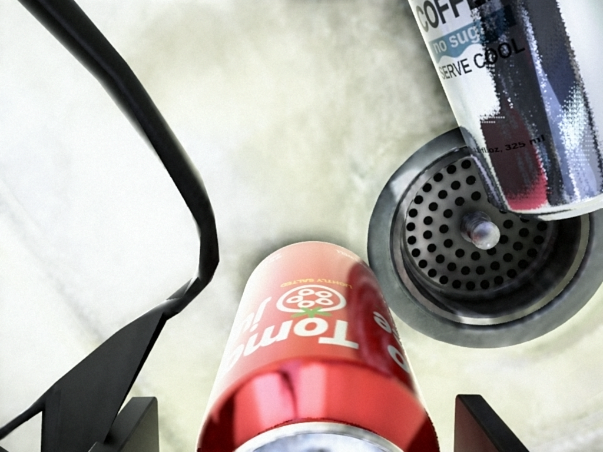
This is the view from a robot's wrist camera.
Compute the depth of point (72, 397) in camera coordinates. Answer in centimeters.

12.1 cm.

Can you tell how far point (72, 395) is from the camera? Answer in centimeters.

12.1 cm.

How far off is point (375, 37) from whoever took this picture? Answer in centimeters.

18.8 cm.

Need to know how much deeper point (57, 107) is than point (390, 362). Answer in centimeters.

7.8 cm.

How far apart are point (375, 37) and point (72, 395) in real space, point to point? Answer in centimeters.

16.5 cm.

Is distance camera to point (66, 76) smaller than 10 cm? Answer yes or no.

No.

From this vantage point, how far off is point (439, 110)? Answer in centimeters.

19.5 cm.

